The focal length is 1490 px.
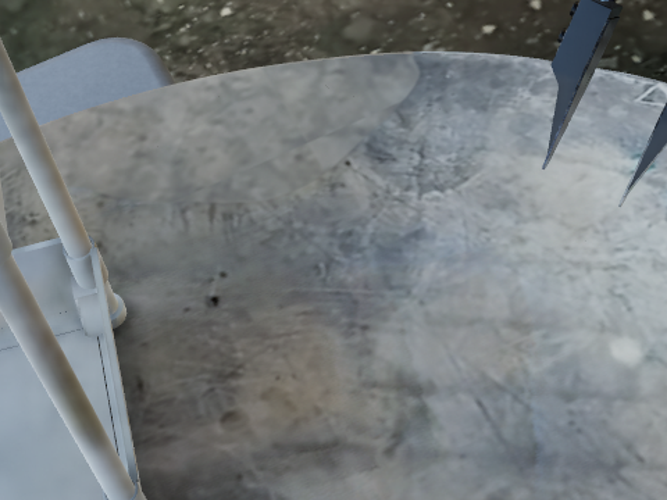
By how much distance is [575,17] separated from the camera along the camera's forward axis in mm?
497

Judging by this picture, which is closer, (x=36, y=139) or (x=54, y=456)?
(x=36, y=139)

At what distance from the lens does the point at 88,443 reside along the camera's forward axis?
26.99 inches

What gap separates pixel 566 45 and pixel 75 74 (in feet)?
3.375

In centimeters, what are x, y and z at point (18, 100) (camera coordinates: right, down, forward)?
(-15.1, -7.2, 71.6)

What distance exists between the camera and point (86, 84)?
1.459 meters

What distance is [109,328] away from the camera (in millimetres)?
798

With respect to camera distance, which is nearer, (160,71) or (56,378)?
(56,378)

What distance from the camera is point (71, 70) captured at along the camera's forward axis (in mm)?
1472

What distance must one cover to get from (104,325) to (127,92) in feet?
2.235

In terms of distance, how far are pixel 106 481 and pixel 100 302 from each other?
0.123m

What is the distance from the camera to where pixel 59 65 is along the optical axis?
147.6 centimetres

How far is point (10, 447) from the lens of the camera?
33.16 inches

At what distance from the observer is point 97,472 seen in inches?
28.04

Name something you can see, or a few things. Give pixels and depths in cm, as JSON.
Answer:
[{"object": "upright rod", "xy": [75, 246], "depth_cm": 81.7}]

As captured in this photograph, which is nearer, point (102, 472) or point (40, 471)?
point (102, 472)

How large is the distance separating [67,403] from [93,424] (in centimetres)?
2.8

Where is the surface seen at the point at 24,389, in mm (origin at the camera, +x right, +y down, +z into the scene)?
(-179, 81, 862)
